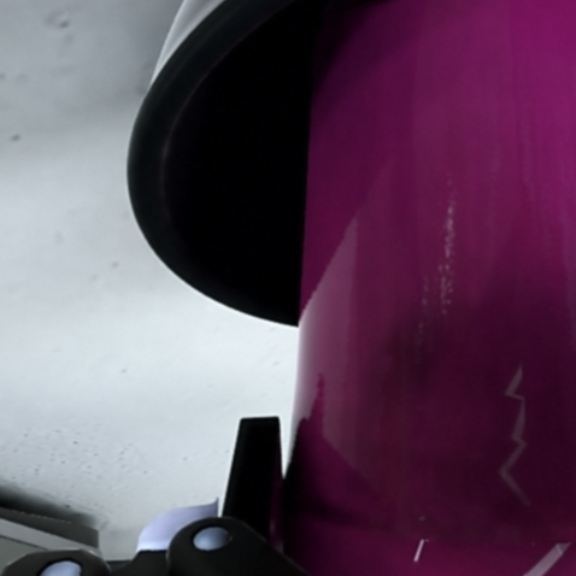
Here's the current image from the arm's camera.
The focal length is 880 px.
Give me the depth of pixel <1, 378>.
353 mm
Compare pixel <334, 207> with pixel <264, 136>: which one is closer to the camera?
pixel <334, 207>
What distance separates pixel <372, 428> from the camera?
134 mm
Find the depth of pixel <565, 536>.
122 mm
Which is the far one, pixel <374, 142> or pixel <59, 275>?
pixel <59, 275>
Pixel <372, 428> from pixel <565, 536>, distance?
31 mm
